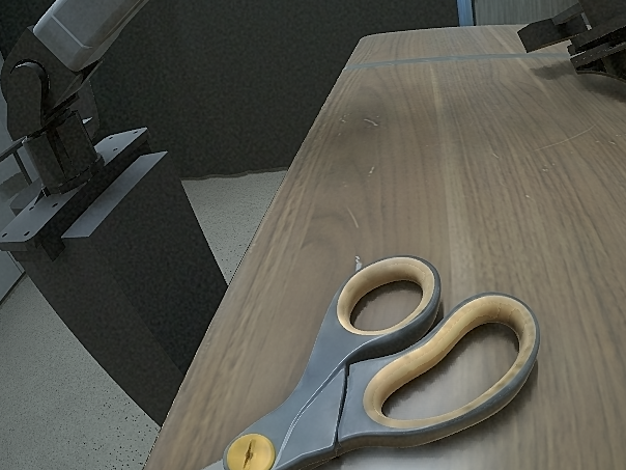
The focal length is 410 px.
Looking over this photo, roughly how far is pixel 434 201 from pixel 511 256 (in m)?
0.061

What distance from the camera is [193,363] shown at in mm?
168

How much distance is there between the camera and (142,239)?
0.353 m

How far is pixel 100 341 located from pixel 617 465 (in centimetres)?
45.9

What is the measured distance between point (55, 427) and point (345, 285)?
1.482 m

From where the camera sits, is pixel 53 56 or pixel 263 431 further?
pixel 53 56

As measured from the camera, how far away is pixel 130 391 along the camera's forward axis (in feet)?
1.564

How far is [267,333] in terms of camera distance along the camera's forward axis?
174 millimetres

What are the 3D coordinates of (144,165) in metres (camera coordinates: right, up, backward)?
(-0.168, 0.068, -0.378)

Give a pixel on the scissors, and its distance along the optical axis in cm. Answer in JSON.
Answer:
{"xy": [335, 383], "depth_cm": 13.3}

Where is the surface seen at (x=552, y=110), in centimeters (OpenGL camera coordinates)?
(19.9, 10.2, -28.7)

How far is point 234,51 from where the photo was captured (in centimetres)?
181.6

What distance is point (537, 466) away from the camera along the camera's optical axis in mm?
101

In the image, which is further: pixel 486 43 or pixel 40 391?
pixel 40 391

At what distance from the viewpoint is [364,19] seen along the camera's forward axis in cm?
157.4

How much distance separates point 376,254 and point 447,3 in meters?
1.684

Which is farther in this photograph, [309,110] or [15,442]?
[309,110]

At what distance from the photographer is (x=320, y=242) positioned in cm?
21.7
